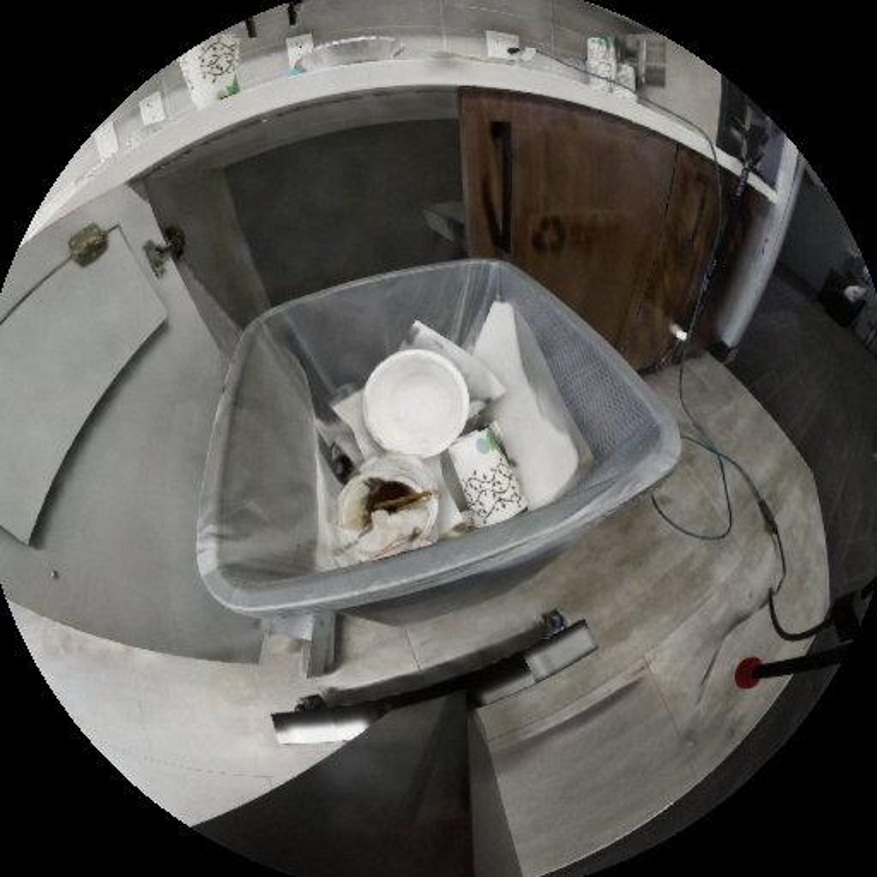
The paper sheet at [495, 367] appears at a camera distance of 0.453 m.
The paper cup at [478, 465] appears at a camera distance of 0.396 m.
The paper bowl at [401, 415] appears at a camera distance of 0.503 m.
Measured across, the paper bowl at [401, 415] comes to 0.153 m.
